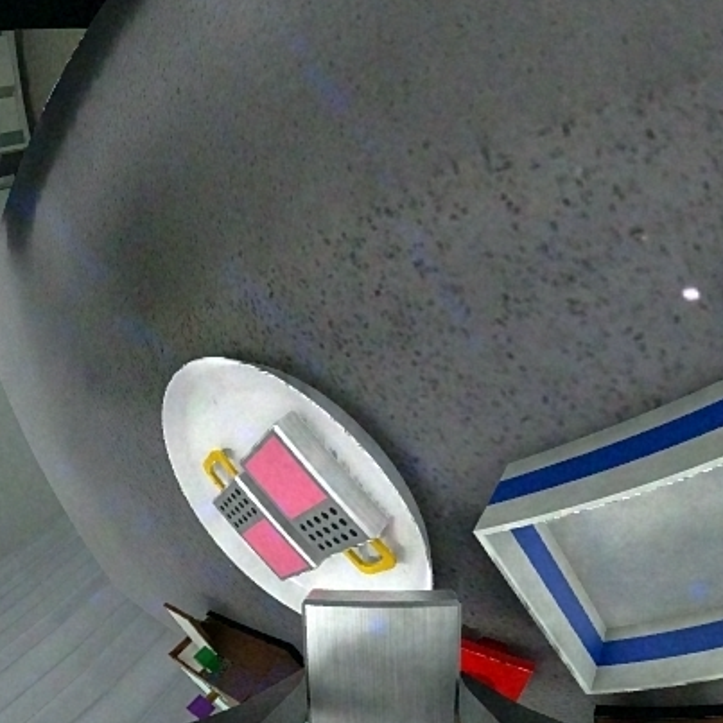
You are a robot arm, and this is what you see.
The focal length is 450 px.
**Question:** Tell me the distance between the camera and the open box at column 612, row 587. Answer in a sentence.
**Answer:** The open box at column 612, row 587 sits 147 mm from the camera.

**Question:** depth of pixel column 158, row 104
Answer in a sentence.
**Answer:** Pixel column 158, row 104 has a depth from the camera of 188 mm.

**Question:** I need to know: is the cartridge at column 383, row 644 nearer the camera than pixel column 65, row 235 is?
**Answer:** Yes.

**Question:** Please give distance of the cartridge at column 383, row 644 from pixel column 311, row 131. Answer in a sentence.
**Answer:** From the cartridge at column 383, row 644 to pixel column 311, row 131 it is 177 mm.

